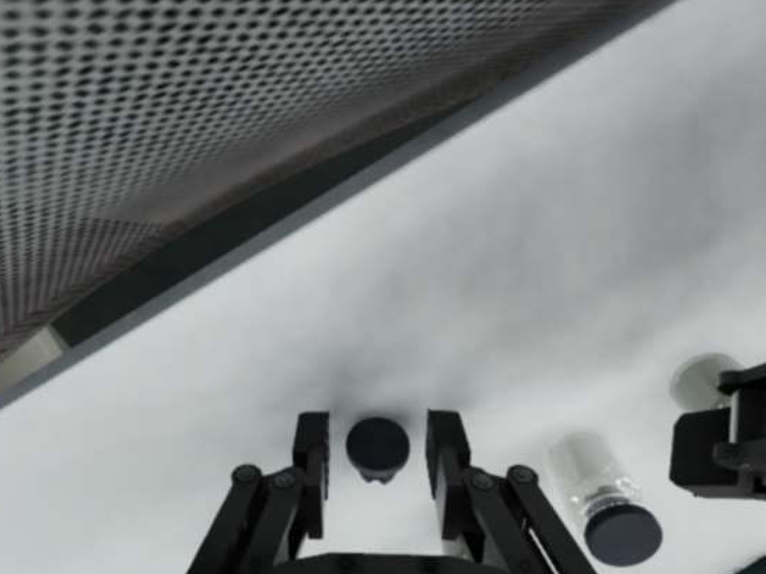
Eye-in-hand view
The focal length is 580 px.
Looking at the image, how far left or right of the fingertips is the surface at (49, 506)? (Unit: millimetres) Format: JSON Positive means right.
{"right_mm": -112}
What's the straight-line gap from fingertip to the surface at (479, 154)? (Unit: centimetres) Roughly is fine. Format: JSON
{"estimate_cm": 8}
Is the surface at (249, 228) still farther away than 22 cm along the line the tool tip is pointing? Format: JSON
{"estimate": true}
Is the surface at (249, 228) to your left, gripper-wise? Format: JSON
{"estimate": true}
